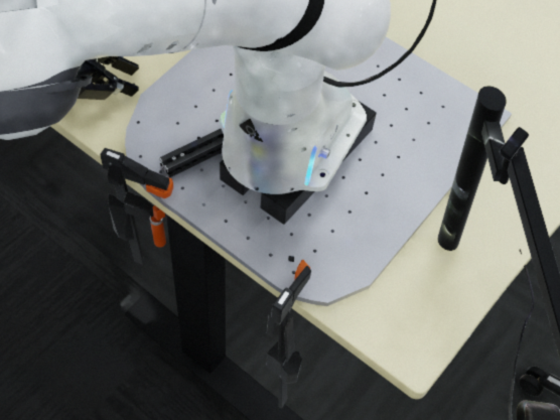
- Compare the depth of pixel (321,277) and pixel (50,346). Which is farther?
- Pixel (50,346).
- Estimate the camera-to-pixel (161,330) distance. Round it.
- 7 ft.
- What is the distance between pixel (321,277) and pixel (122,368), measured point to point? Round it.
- 3 ft.
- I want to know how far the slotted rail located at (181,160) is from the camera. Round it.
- 4 ft.
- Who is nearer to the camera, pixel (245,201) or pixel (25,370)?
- Pixel (245,201).
